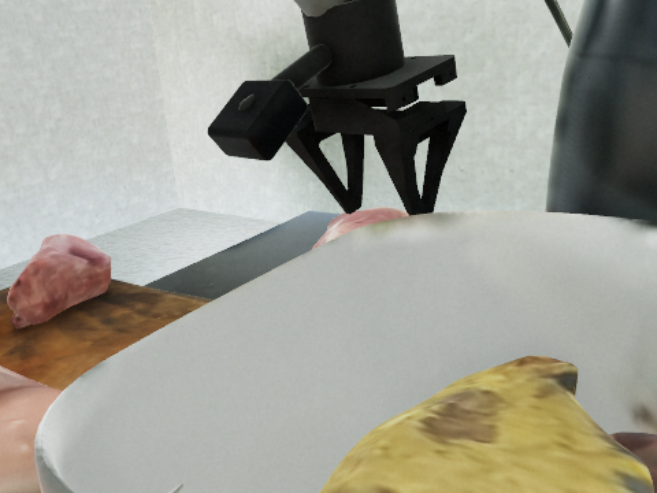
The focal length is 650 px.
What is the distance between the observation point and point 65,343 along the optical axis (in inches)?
14.81

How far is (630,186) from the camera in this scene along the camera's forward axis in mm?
229

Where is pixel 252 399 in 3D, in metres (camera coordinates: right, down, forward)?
(-0.022, 0.043, 0.184)

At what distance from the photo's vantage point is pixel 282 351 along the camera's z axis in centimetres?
19.6

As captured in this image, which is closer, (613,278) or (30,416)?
(30,416)

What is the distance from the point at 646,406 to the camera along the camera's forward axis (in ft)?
0.735

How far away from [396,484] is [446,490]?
0.038 ft

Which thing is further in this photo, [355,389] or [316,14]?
[316,14]

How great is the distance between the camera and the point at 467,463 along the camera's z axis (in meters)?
0.160

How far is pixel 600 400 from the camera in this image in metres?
0.232

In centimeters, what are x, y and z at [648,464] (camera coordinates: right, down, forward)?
(8.2, 5.6, 17.3)

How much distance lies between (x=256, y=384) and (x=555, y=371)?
9.9 centimetres

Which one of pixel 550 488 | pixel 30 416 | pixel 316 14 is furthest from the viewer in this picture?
pixel 316 14

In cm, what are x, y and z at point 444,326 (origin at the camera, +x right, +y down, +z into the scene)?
(4.4, 3.1, 25.3)

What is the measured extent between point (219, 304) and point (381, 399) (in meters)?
0.094

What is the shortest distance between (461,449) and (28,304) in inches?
12.65

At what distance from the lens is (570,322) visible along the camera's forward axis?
0.764 feet

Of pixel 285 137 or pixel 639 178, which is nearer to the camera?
pixel 639 178

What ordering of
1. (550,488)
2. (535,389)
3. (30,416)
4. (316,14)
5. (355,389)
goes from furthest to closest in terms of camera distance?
(316,14)
(355,389)
(535,389)
(30,416)
(550,488)

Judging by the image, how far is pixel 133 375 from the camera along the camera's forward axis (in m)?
0.148

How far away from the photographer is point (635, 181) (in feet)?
0.745

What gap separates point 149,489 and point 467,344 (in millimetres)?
140

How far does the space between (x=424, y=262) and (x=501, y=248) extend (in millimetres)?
28
